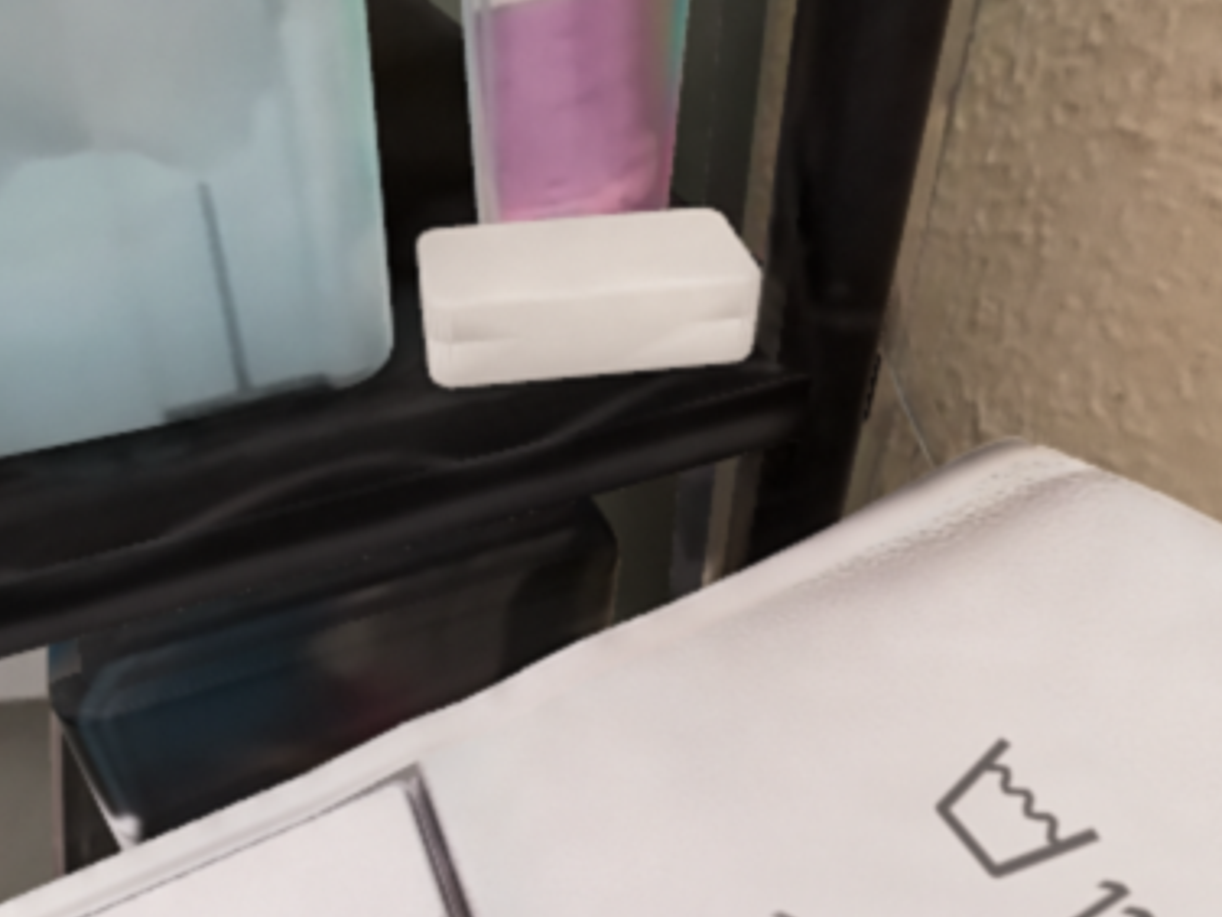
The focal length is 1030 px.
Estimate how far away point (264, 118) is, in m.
0.24
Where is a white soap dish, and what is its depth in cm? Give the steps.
Pixel: (654, 339)
Edges: (429, 362), (753, 339)
Size in the image = sqrt((753 - 429)^2 + (362 - 339)^2) = 325 px
Real size ≈ 9.2 cm
Distance from the camera = focal length * real size / size in the image = 1030 * 9.2 / 325 = 29.2 cm
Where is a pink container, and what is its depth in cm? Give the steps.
Pixel: (615, 102)
Edges: (468, 89), (679, 86)
Size in the image = sqrt((679 - 468)^2 + (89 - 86)^2) = 211 px
Real size ≈ 6.8 cm
Distance from the camera = focal length * real size / size in the image = 1030 * 6.8 / 211 = 33.2 cm
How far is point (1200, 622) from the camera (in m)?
0.19
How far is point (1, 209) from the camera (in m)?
0.23
